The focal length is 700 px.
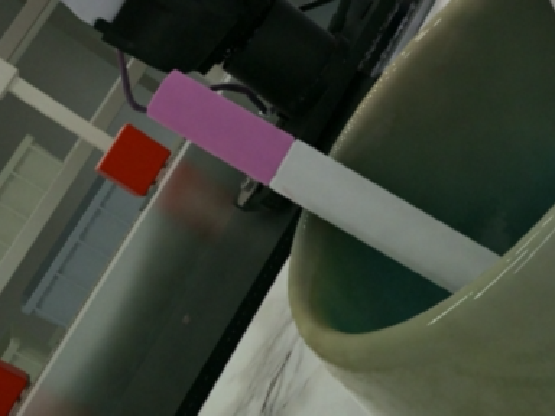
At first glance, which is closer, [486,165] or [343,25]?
[486,165]

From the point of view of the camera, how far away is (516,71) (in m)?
0.171

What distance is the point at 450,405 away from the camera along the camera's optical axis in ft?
0.333

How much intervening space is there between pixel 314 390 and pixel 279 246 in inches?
5.64

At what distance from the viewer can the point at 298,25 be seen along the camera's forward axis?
0.449 m

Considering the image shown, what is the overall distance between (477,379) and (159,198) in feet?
2.650

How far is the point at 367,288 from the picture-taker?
0.550 ft

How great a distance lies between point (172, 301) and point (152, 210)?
342mm

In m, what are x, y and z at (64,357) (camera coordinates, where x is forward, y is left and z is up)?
(0.821, 0.252, -0.177)

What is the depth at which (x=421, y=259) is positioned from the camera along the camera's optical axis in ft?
0.492

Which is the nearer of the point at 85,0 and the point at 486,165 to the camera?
the point at 486,165

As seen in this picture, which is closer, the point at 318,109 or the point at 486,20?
the point at 486,20

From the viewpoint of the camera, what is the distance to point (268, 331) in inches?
14.51

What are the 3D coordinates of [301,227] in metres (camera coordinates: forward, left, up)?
(0.157, -0.005, -0.004)

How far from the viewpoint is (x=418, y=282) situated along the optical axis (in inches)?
7.14

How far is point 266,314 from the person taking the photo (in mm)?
383

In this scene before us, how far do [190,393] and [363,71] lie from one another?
245mm
